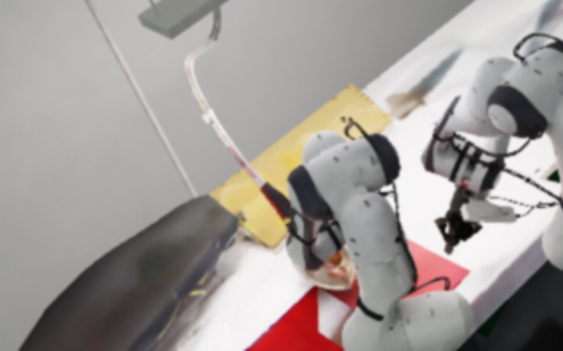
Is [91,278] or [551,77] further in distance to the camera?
[91,278]

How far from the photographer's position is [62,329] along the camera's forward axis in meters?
2.366

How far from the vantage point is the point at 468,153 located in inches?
82.59

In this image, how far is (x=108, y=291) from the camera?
2.418 meters

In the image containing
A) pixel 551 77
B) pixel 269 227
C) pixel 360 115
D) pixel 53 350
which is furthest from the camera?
pixel 360 115

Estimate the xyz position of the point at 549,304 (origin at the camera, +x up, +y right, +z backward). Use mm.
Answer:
(-340, 704, -2519)

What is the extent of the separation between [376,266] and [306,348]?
68.5 centimetres

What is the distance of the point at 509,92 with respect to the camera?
1.709 metres

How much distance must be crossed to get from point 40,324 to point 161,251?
346 millimetres

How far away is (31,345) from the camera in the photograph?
2420 millimetres

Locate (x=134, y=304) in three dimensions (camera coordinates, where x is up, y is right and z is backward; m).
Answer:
(-0.313, -0.356, -2.416)

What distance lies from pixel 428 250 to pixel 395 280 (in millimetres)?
728

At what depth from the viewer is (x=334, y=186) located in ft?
5.733

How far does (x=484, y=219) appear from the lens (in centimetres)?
217.4

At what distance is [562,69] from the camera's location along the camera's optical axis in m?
1.732

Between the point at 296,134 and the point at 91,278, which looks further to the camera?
the point at 296,134

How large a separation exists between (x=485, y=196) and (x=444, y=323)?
19.76 inches

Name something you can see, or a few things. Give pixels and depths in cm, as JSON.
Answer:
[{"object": "long thin cord", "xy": [210, 118], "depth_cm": 244.5}]
